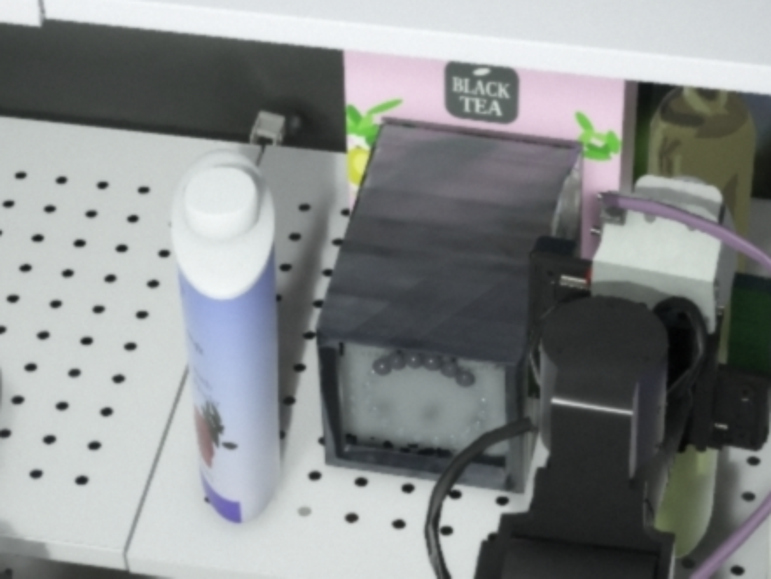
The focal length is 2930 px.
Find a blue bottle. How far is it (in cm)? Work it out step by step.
Position in the image: (238, 488)
Edges: (185, 337), (277, 334)
Size in pixels = √((277 − 185)² + (337 − 334)²) = 92 px
Physical size ≈ 4.9 cm
Distance from the camera = focal length × physical size / size in pixels = 2930 × 4.9 / 92 = 156.1 cm
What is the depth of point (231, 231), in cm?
147.9
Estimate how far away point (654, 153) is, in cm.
163.7
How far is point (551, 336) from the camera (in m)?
1.305
